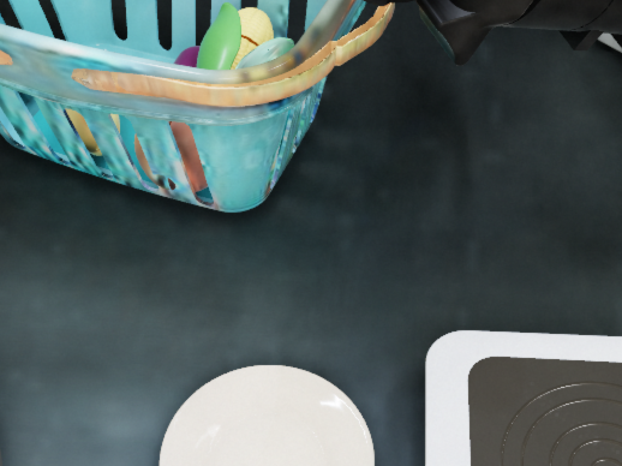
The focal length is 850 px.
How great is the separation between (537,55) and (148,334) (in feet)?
1.107

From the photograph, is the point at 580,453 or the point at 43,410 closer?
the point at 580,453

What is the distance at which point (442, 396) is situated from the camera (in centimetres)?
38.0

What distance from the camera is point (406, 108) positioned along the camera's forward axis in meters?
0.557

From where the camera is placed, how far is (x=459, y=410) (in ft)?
1.231

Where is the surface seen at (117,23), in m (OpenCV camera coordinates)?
(-0.141, -0.152, 0.617)

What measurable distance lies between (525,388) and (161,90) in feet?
0.693

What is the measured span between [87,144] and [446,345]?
9.63 inches

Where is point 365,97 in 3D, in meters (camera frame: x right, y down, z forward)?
(0.036, -0.089, 0.564)

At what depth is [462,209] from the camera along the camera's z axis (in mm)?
499

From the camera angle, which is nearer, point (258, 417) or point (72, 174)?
point (258, 417)

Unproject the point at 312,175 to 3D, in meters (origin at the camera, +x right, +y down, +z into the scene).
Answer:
(0.001, -0.035, 0.516)

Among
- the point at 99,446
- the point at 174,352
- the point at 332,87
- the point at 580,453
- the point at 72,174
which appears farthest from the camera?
the point at 332,87

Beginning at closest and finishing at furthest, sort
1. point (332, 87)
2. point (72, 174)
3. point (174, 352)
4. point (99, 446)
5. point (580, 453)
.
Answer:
1. point (580, 453)
2. point (99, 446)
3. point (174, 352)
4. point (72, 174)
5. point (332, 87)

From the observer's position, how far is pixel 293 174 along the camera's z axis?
1.695 feet

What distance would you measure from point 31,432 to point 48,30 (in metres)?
0.279

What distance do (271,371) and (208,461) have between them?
5.3 centimetres

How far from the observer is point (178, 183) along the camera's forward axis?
0.473 metres

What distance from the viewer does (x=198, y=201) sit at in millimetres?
485

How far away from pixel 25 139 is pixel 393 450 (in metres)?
0.280

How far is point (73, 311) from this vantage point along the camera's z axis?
0.448 m

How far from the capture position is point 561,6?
1.183 feet

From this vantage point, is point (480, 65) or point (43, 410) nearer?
point (43, 410)
